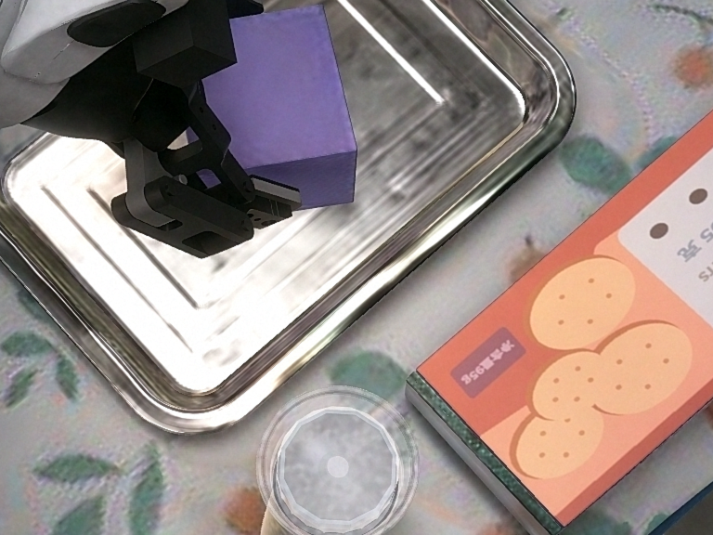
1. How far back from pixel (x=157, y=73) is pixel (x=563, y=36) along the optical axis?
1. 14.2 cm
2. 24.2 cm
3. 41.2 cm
2
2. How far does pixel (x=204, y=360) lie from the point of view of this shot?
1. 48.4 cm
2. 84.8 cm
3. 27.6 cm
2
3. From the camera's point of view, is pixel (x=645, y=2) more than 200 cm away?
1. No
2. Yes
1
